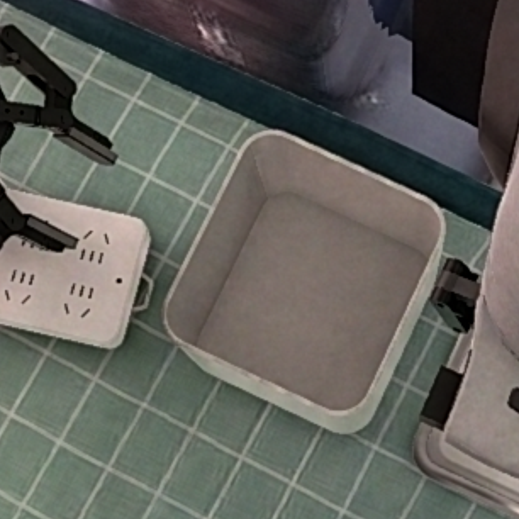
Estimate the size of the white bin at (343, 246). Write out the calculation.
True size ≈ 15.8 cm
Edges: (252, 393), (359, 166)
Size in the image = √((359 - 252)² + (393 - 166)²) = 251 px
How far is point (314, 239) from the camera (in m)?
1.07
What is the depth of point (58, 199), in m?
1.08
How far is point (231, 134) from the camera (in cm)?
109.1
